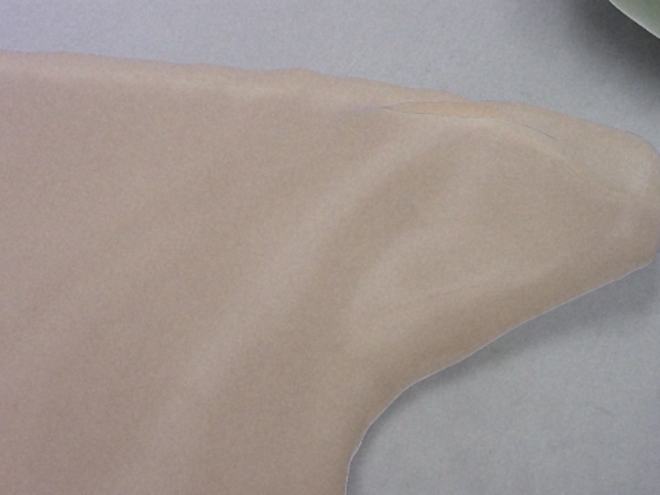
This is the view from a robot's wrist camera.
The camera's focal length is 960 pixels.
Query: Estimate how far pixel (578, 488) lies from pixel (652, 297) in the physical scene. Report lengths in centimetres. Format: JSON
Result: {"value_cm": 8.5}
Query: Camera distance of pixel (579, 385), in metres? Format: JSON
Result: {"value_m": 0.345}
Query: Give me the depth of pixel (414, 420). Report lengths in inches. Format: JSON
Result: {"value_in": 13.5}
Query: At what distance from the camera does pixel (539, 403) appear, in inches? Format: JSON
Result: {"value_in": 13.5}
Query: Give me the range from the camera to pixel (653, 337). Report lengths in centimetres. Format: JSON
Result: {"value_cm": 35.4}
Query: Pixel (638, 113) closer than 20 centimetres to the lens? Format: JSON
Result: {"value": false}
